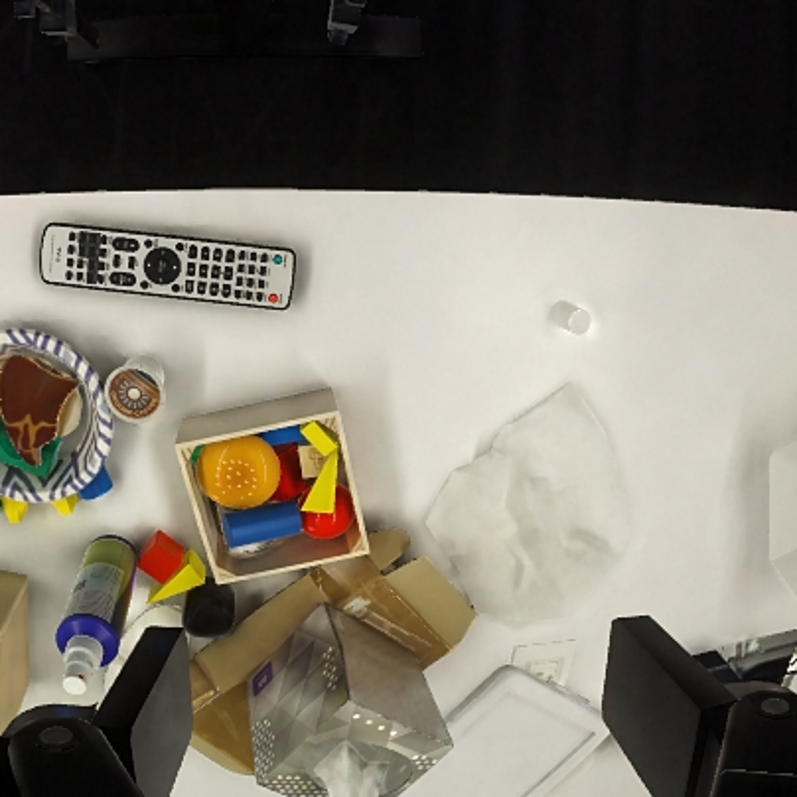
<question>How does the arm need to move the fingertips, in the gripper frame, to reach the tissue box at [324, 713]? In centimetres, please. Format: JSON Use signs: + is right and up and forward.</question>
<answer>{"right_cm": -1.9, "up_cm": -23.0, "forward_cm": 37.4}</answer>
